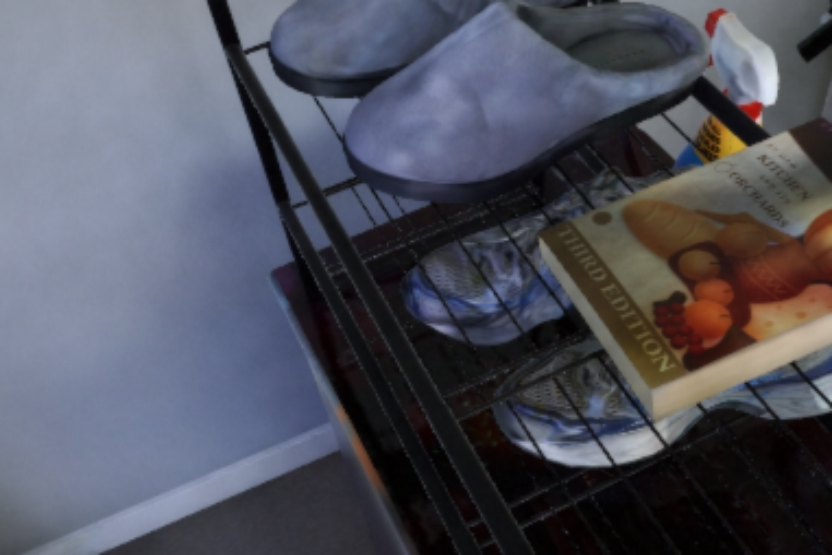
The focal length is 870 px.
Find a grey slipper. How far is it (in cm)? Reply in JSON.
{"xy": [509, 77], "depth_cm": 53.9}
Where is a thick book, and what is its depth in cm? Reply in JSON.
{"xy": [684, 258], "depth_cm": 49.1}
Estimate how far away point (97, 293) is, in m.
1.23
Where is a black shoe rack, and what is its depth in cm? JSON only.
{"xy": [241, 71], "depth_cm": 67.6}
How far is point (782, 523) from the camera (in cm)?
74.7
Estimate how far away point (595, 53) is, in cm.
60.6
